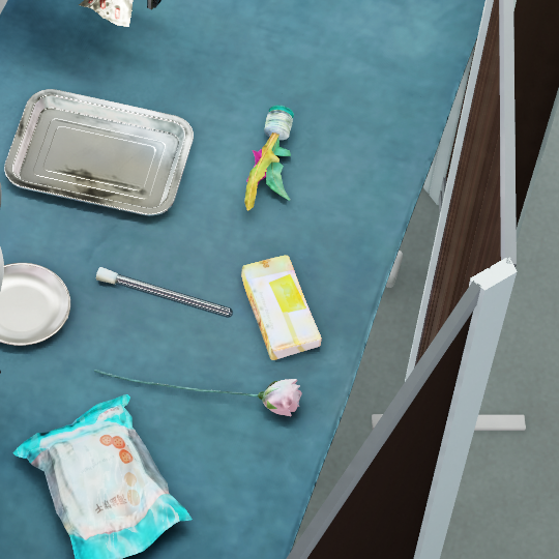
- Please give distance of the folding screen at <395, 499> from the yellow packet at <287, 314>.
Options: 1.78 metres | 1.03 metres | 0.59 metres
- 1.03 metres
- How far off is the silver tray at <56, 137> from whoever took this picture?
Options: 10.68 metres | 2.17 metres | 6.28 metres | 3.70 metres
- 3.70 metres
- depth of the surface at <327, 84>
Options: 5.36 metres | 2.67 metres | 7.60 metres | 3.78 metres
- 3.78 metres
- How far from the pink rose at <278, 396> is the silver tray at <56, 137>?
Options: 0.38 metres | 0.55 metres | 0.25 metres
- 0.55 metres
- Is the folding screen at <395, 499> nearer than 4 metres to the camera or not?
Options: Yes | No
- Yes
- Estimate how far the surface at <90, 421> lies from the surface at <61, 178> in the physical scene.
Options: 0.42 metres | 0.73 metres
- 0.42 metres
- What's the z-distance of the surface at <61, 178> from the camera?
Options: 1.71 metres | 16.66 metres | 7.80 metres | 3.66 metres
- 3.66 metres
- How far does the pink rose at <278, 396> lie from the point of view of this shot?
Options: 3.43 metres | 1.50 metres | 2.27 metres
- 3.43 metres
